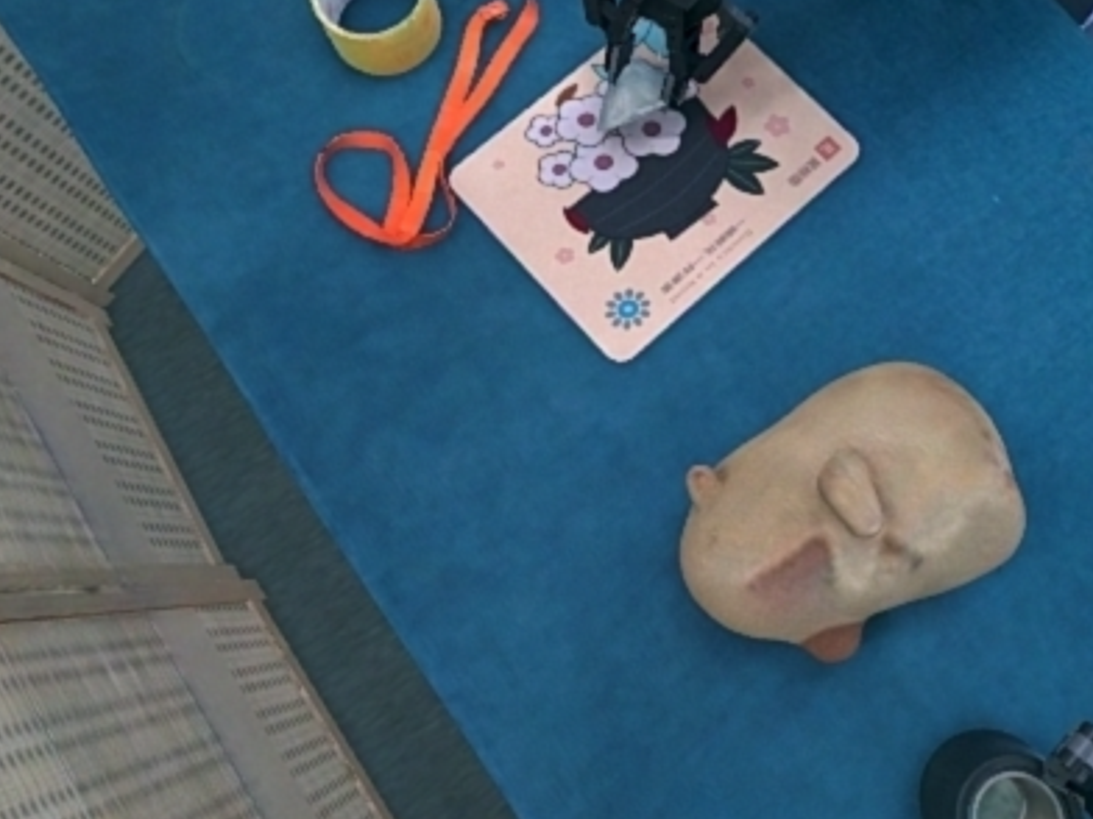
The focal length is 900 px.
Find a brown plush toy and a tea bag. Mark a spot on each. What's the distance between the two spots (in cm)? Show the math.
Brown plush toy: at (790, 533), depth ~ 54.3 cm
Tea bag: at (625, 98), depth ~ 67.3 cm
Gap in the image plane ~ 31.7 cm
Depth gap = 67.3 - 54.3 = 13.0 cm
Total distance = sqrt(gap in the image plane**2 + depth gap**2) = sqrt(31.7**2 + 13.0**2) = 34.3 cm
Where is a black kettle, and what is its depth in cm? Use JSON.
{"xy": [971, 761], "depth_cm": 57.1}
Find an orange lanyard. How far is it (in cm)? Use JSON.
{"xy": [411, 221], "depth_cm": 69.4}
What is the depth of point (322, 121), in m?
0.725
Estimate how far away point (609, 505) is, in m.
0.656
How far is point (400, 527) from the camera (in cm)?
65.1
